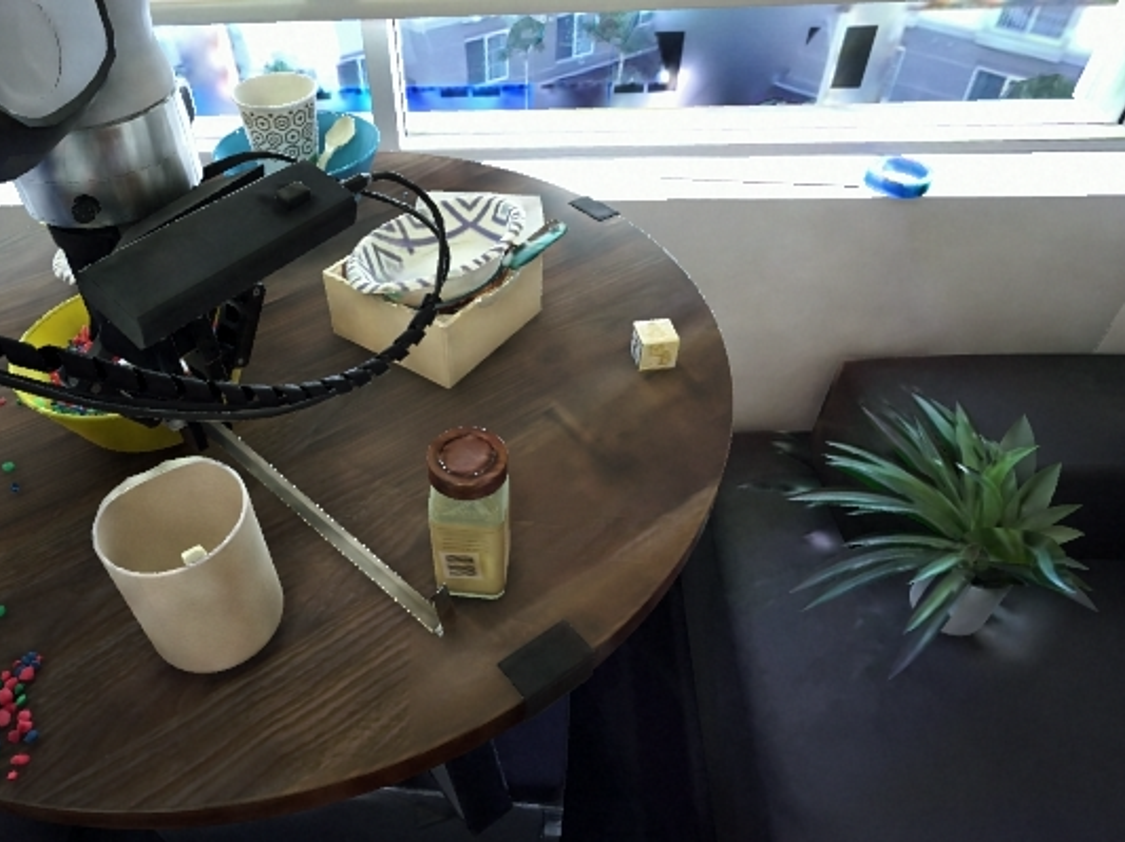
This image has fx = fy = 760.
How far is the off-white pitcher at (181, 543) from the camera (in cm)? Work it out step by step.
Physical size ≈ 12.5 cm
Endpoints: (149, 471), (236, 666)
Size in the image = √((236 - 149)² + (666 - 471)²) = 214 px
Depth = focal length × physical size / size in the image = 760 × 12.5 / 214 = 44.4 cm
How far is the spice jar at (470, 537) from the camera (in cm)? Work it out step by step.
Physical size ≈ 4.4 cm
Endpoints: (430, 537), (508, 537)
Size in the image = 508 - 430 = 78 px
Depth = focal length × physical size / size in the image = 760 × 4.4 / 78 = 42.9 cm
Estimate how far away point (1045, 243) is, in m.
1.220
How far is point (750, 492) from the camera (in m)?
1.395
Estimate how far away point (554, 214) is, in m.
0.811
